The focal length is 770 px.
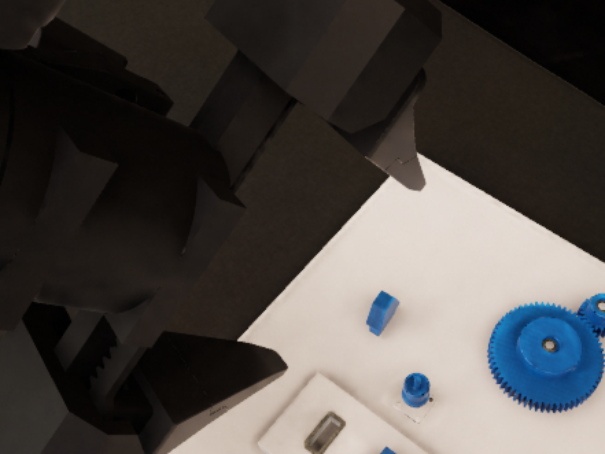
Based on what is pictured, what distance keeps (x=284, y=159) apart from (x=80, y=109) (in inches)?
13.47

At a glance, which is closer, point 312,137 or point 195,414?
point 195,414

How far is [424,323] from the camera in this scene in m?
0.440

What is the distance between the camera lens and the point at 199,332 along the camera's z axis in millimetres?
454

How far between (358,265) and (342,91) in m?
0.277

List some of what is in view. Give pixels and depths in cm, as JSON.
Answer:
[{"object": "blue round disc", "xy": [542, 377], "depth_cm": 40.5}, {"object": "small blue gear", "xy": [598, 318], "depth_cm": 41.6}]

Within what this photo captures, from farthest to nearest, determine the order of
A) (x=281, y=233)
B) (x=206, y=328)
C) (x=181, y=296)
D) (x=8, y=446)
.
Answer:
(x=281, y=233), (x=206, y=328), (x=8, y=446), (x=181, y=296)

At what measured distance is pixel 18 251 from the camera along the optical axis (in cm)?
17.1

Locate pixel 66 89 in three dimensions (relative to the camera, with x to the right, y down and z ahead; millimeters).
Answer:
(-54, -31, 181)

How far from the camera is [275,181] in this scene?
510 mm

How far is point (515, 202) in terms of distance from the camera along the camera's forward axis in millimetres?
490

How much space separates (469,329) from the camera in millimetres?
436

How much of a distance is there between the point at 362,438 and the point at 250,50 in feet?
0.825

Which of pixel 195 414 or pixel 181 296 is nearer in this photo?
pixel 181 296

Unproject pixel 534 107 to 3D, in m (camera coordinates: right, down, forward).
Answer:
(0.160, -0.082, 0.527)

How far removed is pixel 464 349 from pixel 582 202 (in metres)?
0.134

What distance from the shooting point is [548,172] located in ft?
1.641

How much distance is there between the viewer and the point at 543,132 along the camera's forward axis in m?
0.516
